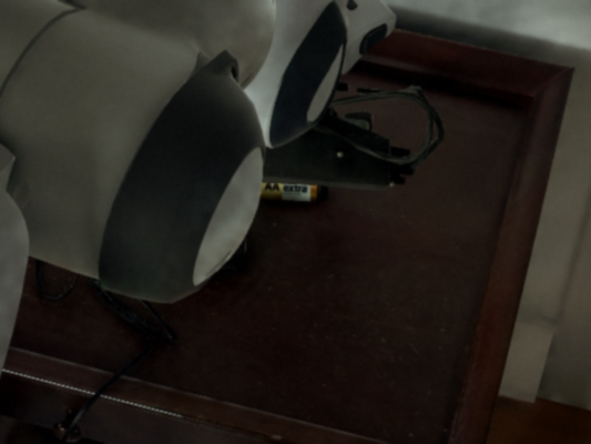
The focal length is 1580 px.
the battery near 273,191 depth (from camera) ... 1.37 m
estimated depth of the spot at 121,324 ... 1.32 m
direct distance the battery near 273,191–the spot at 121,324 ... 0.18 m
